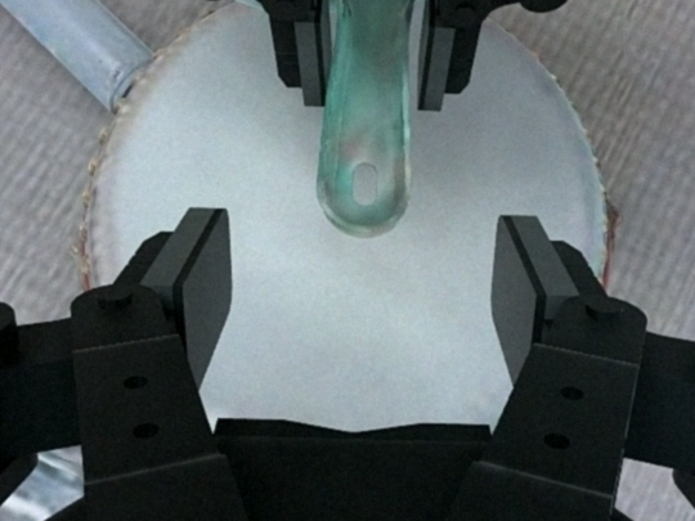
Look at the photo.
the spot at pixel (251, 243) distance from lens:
12 in
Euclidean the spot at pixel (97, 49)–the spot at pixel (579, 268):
14 in
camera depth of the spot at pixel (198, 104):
13 in
